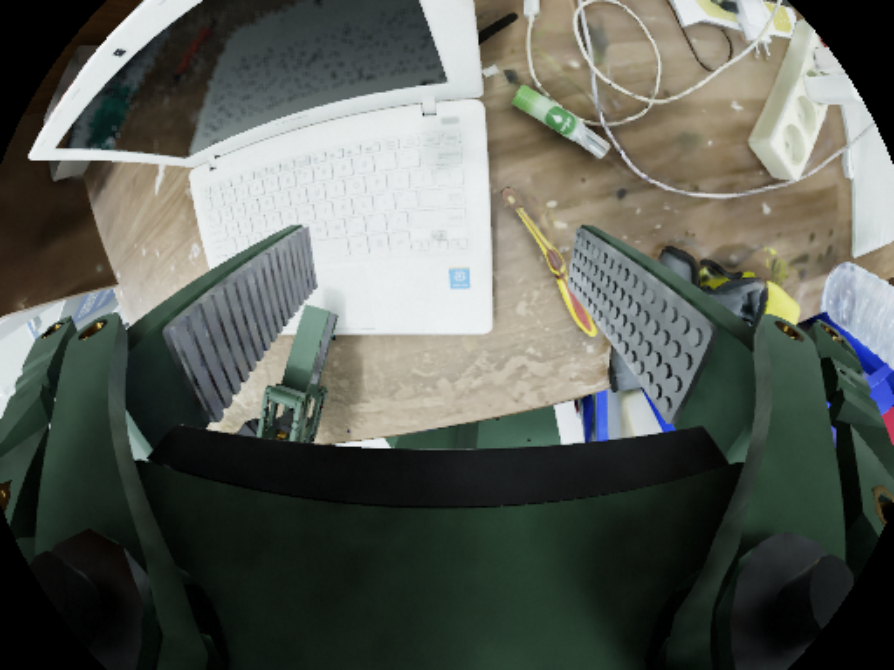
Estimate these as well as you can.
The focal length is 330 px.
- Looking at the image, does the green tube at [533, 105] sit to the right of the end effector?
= Yes
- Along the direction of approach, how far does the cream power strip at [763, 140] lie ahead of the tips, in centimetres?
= 10.7
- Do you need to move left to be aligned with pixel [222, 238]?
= Yes
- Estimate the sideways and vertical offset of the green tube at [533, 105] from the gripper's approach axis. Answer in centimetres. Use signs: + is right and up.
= (6.8, 7.5)
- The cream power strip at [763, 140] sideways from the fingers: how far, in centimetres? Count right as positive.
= 28.8
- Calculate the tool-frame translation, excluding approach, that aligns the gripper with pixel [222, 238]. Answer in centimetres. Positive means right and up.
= (-22.7, -2.6)
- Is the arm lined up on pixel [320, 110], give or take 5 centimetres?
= No
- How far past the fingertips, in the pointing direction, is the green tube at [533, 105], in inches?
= 5.7
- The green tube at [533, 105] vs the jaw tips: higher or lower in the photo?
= Higher
